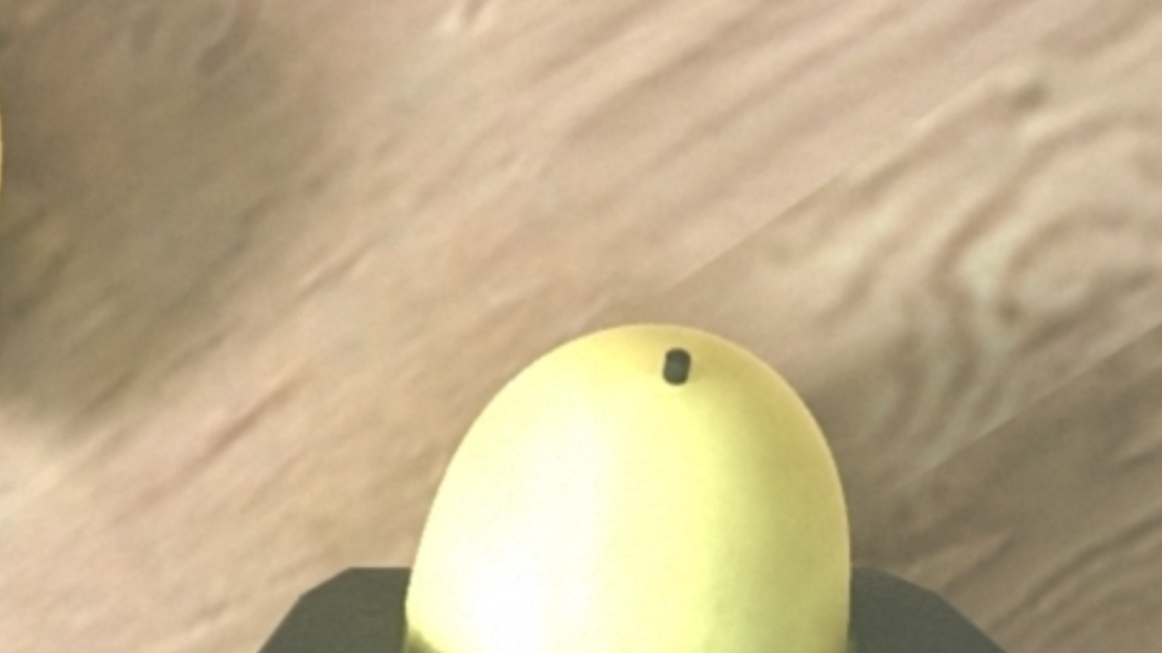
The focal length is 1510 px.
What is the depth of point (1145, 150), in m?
0.237
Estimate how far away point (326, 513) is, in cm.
25.4
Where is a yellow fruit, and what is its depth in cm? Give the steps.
Position in the image: (540, 626)
Edge pixels: (408, 631), (846, 631)
Span in the image = 846 - 408 = 438 px
Actual span ~ 5.4 cm
Depth = focal length * actual span / span in the image = 1510 * 5.4 / 438 = 18.6 cm
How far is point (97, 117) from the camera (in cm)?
23.7
